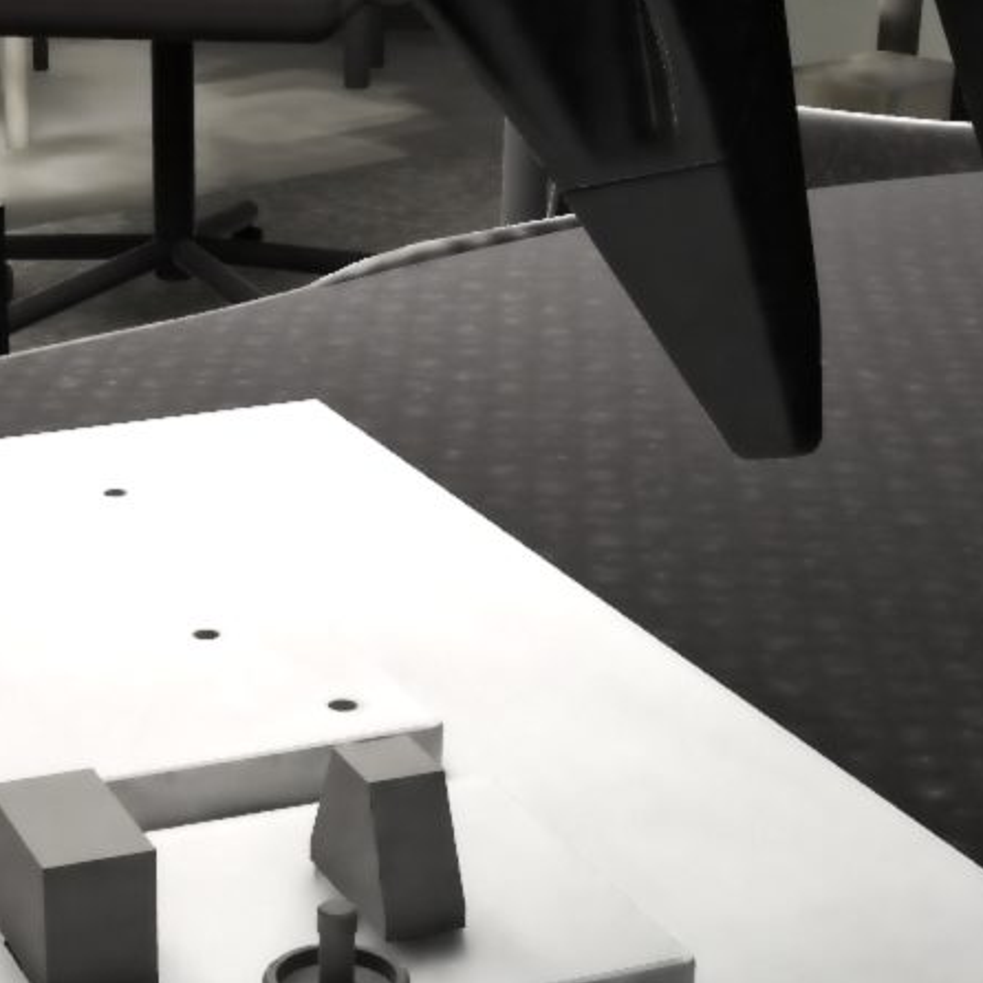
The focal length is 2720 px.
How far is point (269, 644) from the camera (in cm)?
37.1
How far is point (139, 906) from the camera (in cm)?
27.9
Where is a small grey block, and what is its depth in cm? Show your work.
Location: (395, 796)
Edges: (365, 743), (396, 940)
Span in the image = √((396 − 365)² + (940 − 743)²) = 199 px
True span ≈ 2.2 cm
Depth = focal length × true span / span in the image = 2720 × 2.2 / 199 = 30.1 cm
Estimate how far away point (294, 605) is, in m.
0.384
